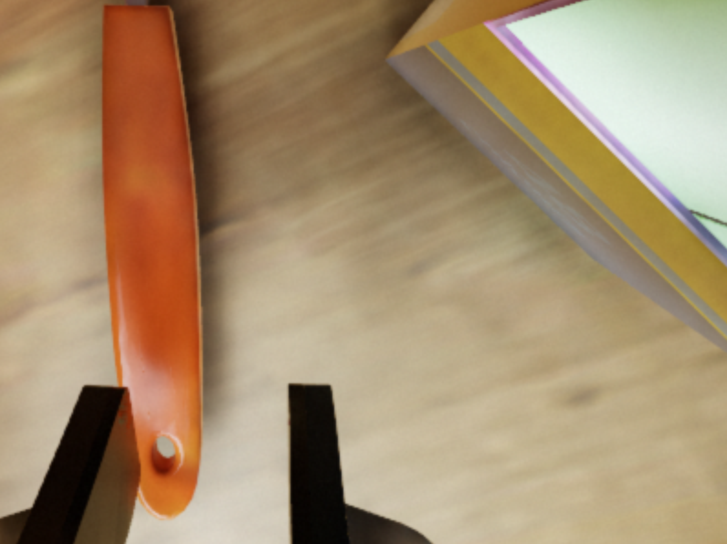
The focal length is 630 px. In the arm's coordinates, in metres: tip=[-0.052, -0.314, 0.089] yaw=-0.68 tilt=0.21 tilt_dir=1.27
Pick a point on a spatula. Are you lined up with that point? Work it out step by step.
Spatula: pixel (148, 336)
Spot straight below the gripper: (237, 352)
Error right in the image ~ -0.015 m
Error up in the image ~ 0.011 m
Image right, in the arm's axes = (cos(yaw), sin(yaw)) = (cos(-0.68), sin(-0.68)) = (0.778, -0.629)
Image up, in the arm's axes = (-sin(yaw), cos(yaw)) = (0.629, 0.778)
Move = error right * image right + error up * image up = -0.015 * (0.778, -0.629) + 0.011 * (0.629, 0.778) = (-0.005, 0.018) m
New position = tip + move = (-0.052, -0.314) + (-0.005, 0.018) = (-0.057, -0.296) m
Length of the move = sqrt((-0.005)**2 + 0.018**2) = 0.019 m
Lined up (within 0.02 m)? 0.019 < 0.02, so yes
